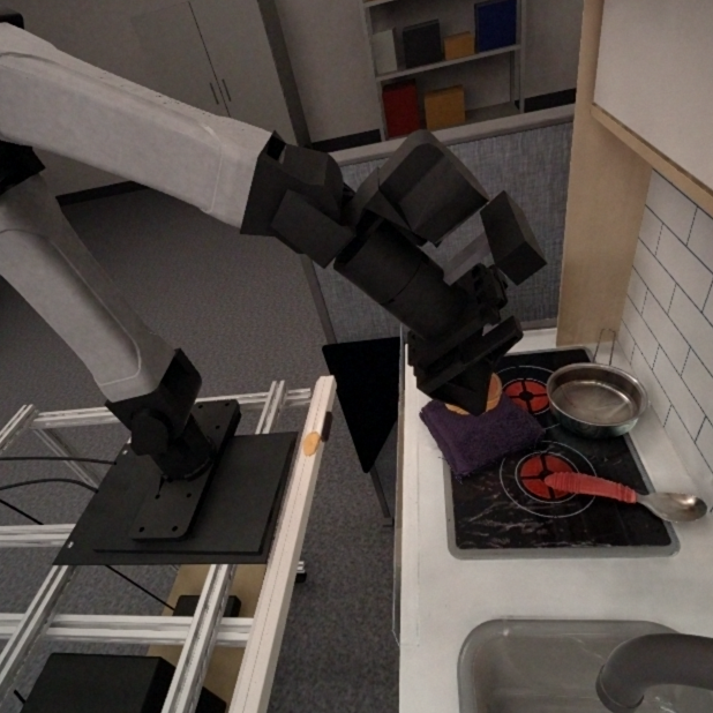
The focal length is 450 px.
(1) Judging from the image, how far is the purple towel at x=468, y=456 from the point at x=25, y=58?
A: 39.6 inches
B: 18.7 inches
C: 177.7 inches
D: 83.9 inches
Solution: B
(2) Judging from the image, how far is the spoon at x=674, y=511 from the silver pot at x=594, y=387?
A: 6.5 inches
B: 3.4 inches
Solution: A
(3) Judging from the image, how far is the point at x=0, y=466 from the point at x=21, y=275?
A: 108.2 inches
B: 42.8 inches
C: 68.0 inches
D: 172.1 inches
Solution: C
(4) Judging from the image, how far is the point at x=275, y=517 from the point at x=64, y=699?
A: 38.5 inches
B: 20.4 inches
Solution: B
(5) Judging from the image, how far is the point at x=479, y=282 from the point at x=457, y=193?
A: 4.0 inches
B: 2.3 inches
Solution: A
(6) Which of the silver pot at x=594, y=387 and the spoon at x=674, y=511 is the camera farther from?
A: the spoon
B: the silver pot
Solution: B
